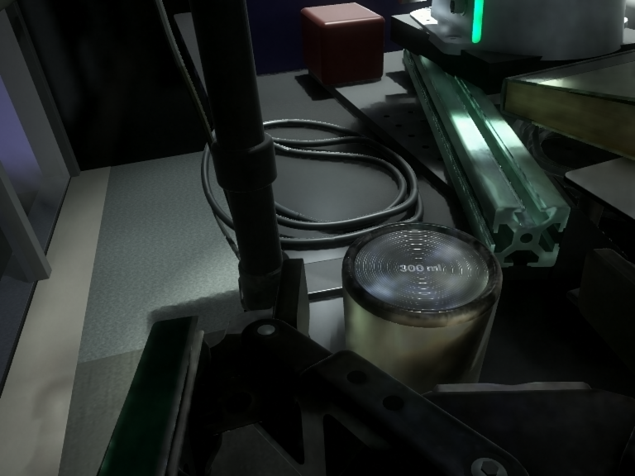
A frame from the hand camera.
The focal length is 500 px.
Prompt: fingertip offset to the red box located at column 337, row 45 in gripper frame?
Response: Left: 0.027 m, up: 0.050 m and forward: 0.419 m

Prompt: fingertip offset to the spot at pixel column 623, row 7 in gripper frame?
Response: Right: 0.210 m, up: 0.084 m and forward: 0.311 m

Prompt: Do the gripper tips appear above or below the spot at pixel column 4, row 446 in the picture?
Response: Above

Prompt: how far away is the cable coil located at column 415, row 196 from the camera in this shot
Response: 0.351 m

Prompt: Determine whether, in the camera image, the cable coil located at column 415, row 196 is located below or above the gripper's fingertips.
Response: Above

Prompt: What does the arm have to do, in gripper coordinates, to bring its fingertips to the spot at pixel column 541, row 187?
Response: Right: 0.083 m, down: 0.010 m and forward: 0.114 m

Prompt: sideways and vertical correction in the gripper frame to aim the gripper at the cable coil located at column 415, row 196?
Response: Right: 0.026 m and down: 0.039 m

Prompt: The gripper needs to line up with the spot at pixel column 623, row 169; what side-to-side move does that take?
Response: Right: 0.126 m

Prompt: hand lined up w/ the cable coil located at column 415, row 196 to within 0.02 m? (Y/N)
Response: N

